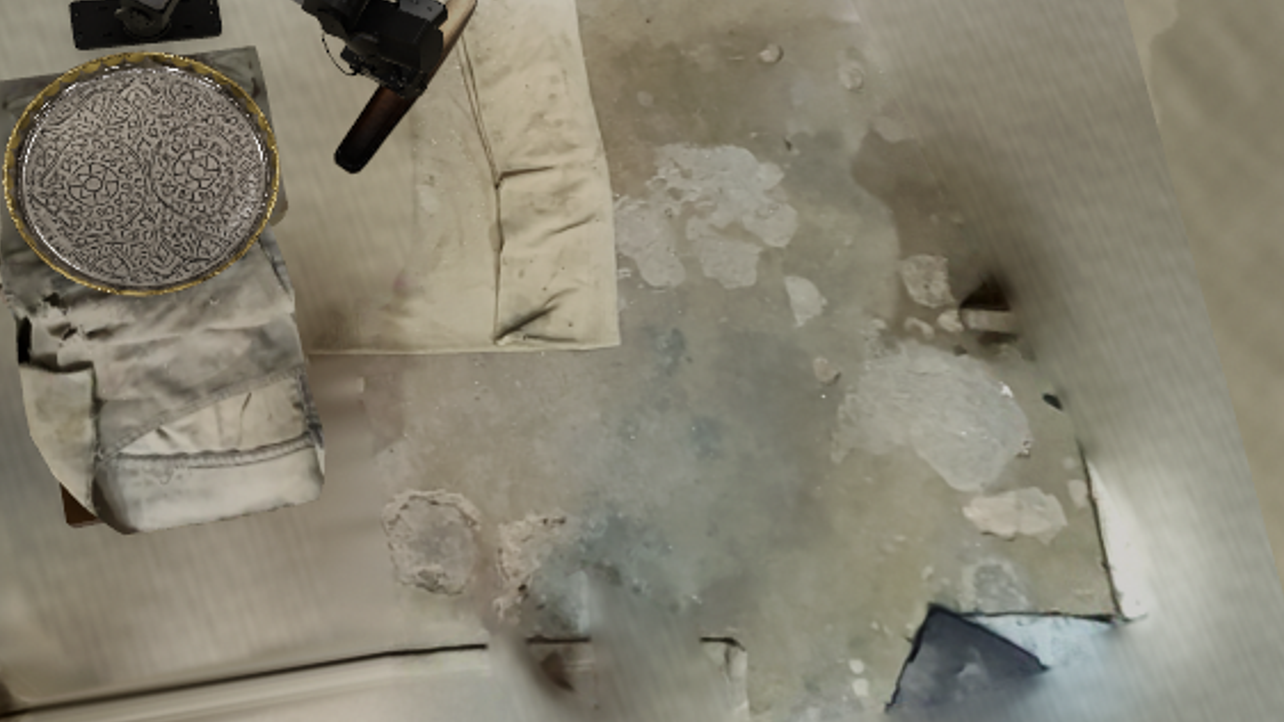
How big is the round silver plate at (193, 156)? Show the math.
Real span ≈ 31.3 cm
Edges: (2, 172), (278, 172)
Span in pixels = 278 − 2 = 276 px
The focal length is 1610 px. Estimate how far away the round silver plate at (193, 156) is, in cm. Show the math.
Depth = focal length × real span / span in pixels = 1610 × 31.3 / 276 = 182.6 cm
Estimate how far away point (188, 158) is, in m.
1.913
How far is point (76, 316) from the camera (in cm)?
183.4
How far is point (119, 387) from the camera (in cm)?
184.7
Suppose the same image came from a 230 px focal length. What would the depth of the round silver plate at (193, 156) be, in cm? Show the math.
Depth = focal length × real span / span in pixels = 230 × 31.3 / 276 = 26.1 cm
